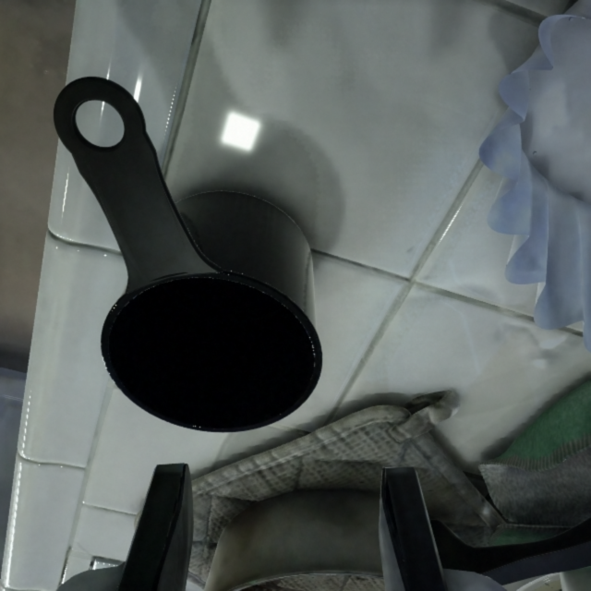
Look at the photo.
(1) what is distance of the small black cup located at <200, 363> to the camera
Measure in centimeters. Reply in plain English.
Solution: Close to 26.8 cm.
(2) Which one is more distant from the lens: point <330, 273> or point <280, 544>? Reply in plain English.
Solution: I'd go with point <280, 544>.
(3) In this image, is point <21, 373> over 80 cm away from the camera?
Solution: Yes.
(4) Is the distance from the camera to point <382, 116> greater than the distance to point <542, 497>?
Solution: No.
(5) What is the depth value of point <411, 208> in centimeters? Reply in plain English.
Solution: Close to 25.2 cm.
